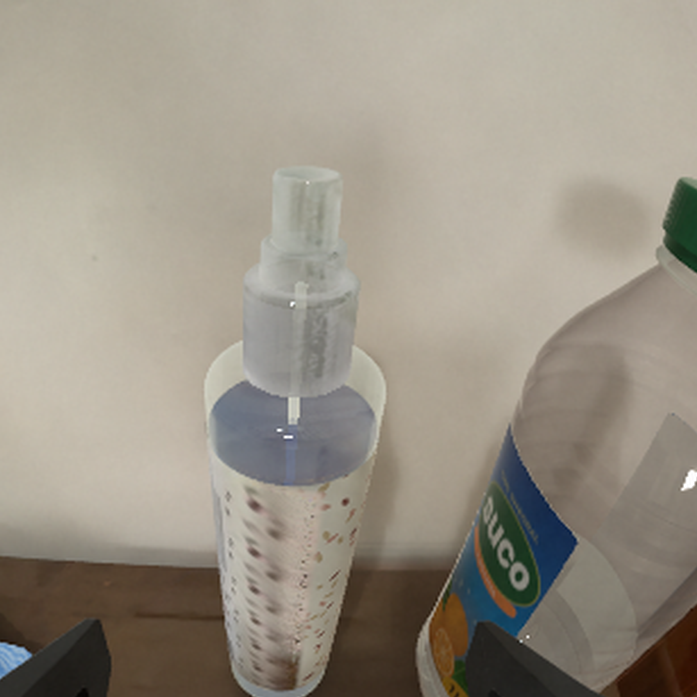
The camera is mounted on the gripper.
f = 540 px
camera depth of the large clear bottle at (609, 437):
10.9 centimetres
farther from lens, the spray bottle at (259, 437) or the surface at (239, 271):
the surface at (239, 271)
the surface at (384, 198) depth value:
18.5 centimetres
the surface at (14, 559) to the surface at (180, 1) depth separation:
10.9 centimetres
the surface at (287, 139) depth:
17.1 centimetres
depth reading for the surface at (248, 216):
18.5 centimetres
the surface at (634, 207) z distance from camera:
18.8 centimetres
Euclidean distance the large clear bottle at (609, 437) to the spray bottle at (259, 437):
7.8 centimetres
